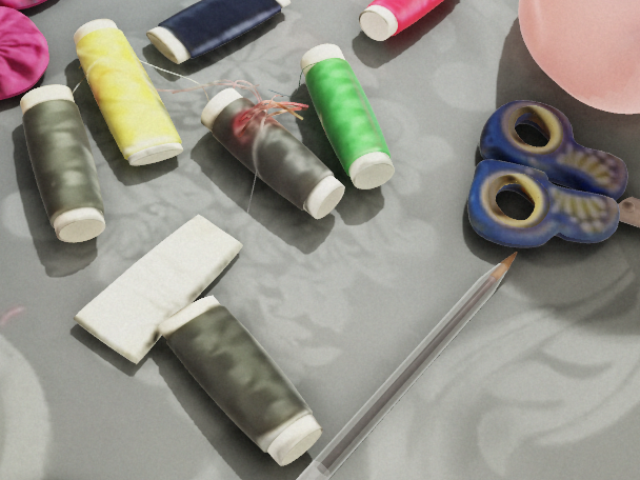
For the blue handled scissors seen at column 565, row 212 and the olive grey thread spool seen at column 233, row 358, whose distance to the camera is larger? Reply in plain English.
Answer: Seen from the camera, of the blue handled scissors seen at column 565, row 212 and the olive grey thread spool seen at column 233, row 358 the further one is the blue handled scissors.
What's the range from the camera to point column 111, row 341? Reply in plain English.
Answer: Relative to the camera, point column 111, row 341 sits at a depth of 0.312 meters.
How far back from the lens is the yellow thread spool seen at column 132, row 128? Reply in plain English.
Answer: The distance from the camera to the yellow thread spool seen at column 132, row 128 comes out to 0.352 meters.
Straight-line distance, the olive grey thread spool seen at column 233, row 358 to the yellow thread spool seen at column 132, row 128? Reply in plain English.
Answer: Measured point to point, the olive grey thread spool seen at column 233, row 358 and the yellow thread spool seen at column 132, row 128 are 0.098 meters apart.
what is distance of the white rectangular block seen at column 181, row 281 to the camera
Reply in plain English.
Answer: The white rectangular block seen at column 181, row 281 sits 0.327 meters from the camera.
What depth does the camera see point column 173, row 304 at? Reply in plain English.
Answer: Looking through the camera, point column 173, row 304 is about 0.322 meters away.
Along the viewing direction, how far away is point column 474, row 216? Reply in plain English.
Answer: From the viewpoint of this photo, point column 474, row 216 is 0.354 meters away.
